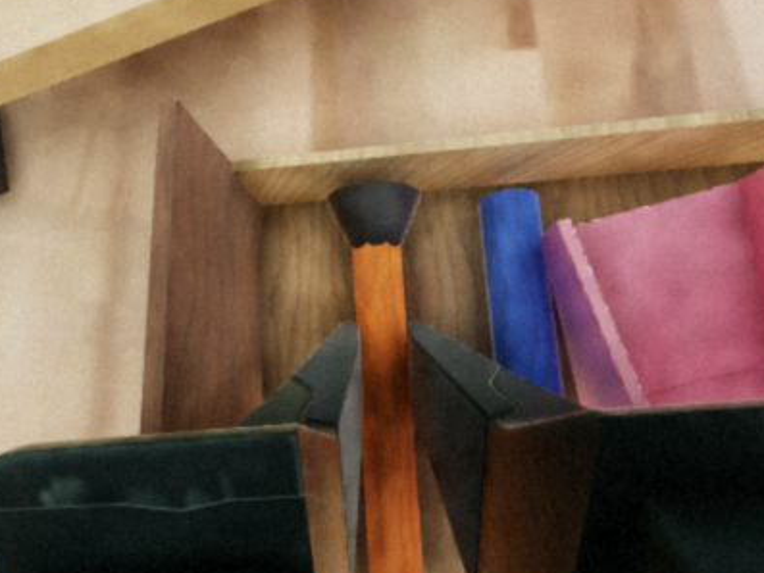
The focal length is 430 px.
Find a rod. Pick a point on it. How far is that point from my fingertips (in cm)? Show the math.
Where the fingertips would meet: pixel (381, 343), depth ~ 11.1 cm
Rod: pixel (532, 310), depth ~ 9.9 cm
Ahead = object depth - fingertip depth = 9.9 - 11.1 = -1.2 cm
Right of the fingertips ~ 3.4 cm
Down from the fingertips ~ -0.9 cm
Straight-line distance = sqrt(ahead**2 + right**2 + down**2) = sqrt((-1.2)**2 + 3.4**2 + (-0.9)**2) = 3.7 cm
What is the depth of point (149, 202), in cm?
14.2
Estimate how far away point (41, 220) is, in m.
0.146
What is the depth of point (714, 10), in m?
0.131
